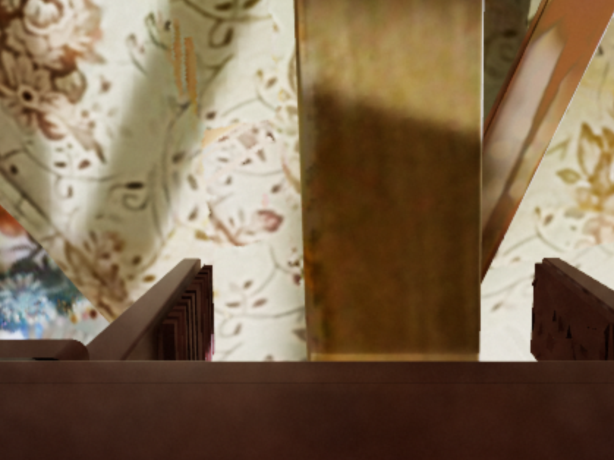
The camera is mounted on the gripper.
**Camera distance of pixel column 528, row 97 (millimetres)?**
387 millimetres.

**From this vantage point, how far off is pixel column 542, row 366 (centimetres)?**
6.5 centimetres.

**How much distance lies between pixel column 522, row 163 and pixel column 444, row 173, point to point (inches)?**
10.7 inches.

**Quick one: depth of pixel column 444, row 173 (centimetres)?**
14.0 centimetres.

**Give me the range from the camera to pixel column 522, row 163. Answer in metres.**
0.394 metres.

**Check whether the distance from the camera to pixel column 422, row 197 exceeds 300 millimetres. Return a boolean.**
False

